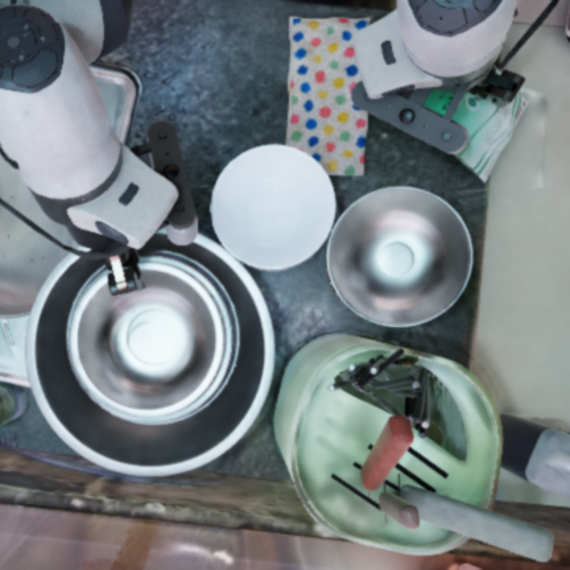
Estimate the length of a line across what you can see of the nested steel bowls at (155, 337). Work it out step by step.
Physical size ≈ 17.5 cm
Opposite edges: (72, 362), (221, 318)
Apparent size = √((221 - 72)² + (362 - 318)²) = 155 px
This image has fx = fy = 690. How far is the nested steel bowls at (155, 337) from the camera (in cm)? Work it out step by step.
Depth = focal length · physical size / apparent size = 690 · 17.5 / 155 = 77.9 cm
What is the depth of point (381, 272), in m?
0.804
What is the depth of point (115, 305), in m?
0.840
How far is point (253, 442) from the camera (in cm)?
87.0
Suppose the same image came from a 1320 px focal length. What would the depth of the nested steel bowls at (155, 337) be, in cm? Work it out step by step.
Depth = focal length · physical size / apparent size = 1320 · 17.5 / 155 = 149.0 cm
